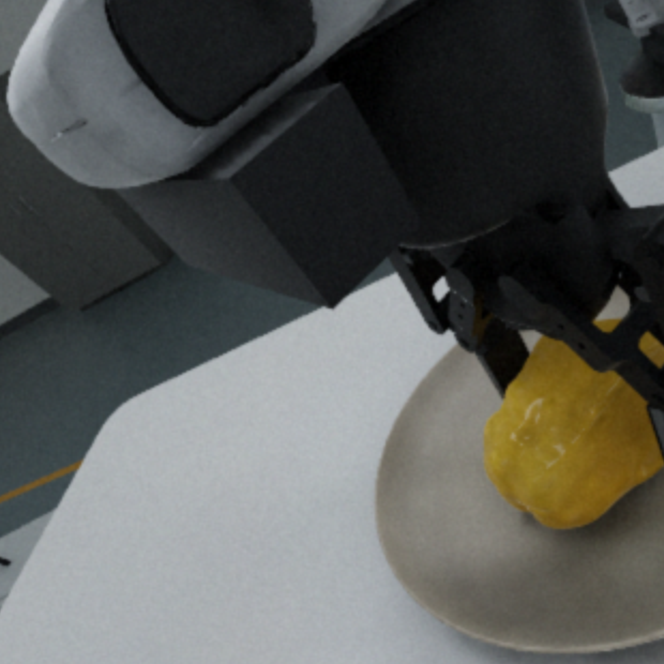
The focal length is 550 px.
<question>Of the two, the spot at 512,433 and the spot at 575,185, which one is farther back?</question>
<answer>My answer is the spot at 512,433.</answer>
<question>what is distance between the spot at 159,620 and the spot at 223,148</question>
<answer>Best guess: 32.5 cm.</answer>
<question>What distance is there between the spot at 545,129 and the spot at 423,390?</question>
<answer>Straight line: 20.4 cm.</answer>
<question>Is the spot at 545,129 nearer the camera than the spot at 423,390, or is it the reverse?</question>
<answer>The spot at 545,129 is nearer.</answer>
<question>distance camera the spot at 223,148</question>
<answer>That's 12.2 cm.</answer>
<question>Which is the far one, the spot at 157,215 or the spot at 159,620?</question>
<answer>That would be the spot at 159,620.</answer>
